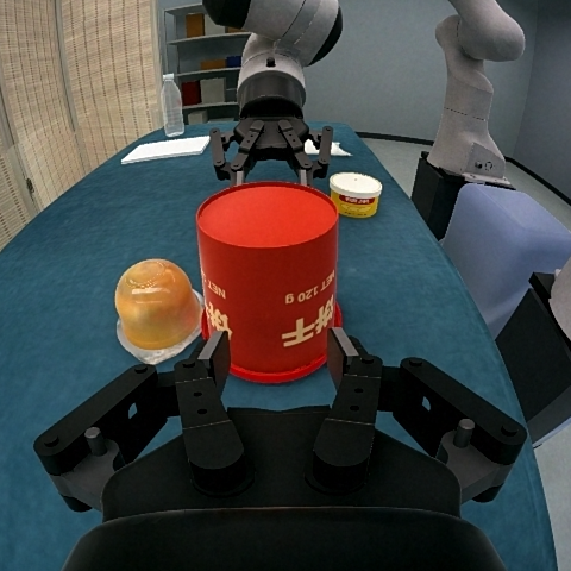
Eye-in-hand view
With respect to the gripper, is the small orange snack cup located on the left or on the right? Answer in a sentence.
From the hand's current position, the small orange snack cup is to the left.
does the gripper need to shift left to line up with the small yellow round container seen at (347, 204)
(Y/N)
N.
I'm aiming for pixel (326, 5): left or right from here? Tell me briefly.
Pixel (326, 5) is positioned to the gripper's right.
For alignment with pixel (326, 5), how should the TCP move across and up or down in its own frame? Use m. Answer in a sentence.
It's 0.059 m right and 0.342 m up in the gripper's frame.
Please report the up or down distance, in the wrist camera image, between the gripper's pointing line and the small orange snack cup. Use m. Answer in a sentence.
For the arm to point straight at the small orange snack cup, its up/down shift in the gripper's own frame is 0.004 m up.
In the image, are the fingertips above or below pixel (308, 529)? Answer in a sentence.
The fingertips appear above pixel (308, 529) in the image.
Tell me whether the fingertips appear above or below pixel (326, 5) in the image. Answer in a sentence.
The fingertips appear below pixel (326, 5) in the image.
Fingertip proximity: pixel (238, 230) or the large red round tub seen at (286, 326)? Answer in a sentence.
When pixel (238, 230) and the large red round tub seen at (286, 326) are compared by distance to the fingertips, the closer is the large red round tub seen at (286, 326).
